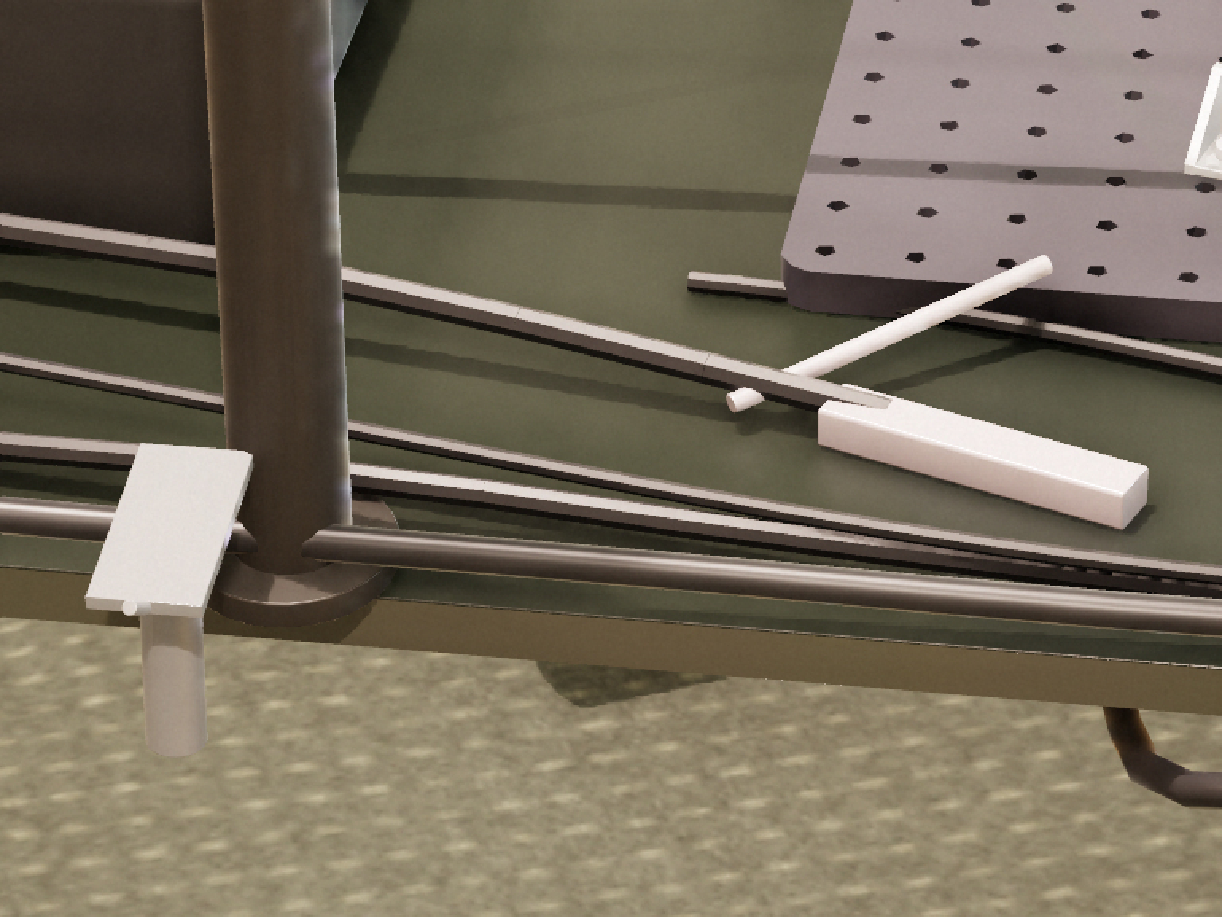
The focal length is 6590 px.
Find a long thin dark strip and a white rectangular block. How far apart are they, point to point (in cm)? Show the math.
Long thin dark strip: pixel (856, 546), depth ~ 172.6 cm
White rectangular block: pixel (934, 448), depth ~ 176.8 cm
Difference across the image ~ 3.3 cm
Depth difference = 176.8 - 172.6 = 4.2 cm
Straight-line distance = sqrt(difference across the image**2 + depth difference**2) = sqrt(3.3**2 + 4.2**2) = 5.3 cm
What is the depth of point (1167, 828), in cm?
289.8
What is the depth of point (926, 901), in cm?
285.3
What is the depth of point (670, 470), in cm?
177.8
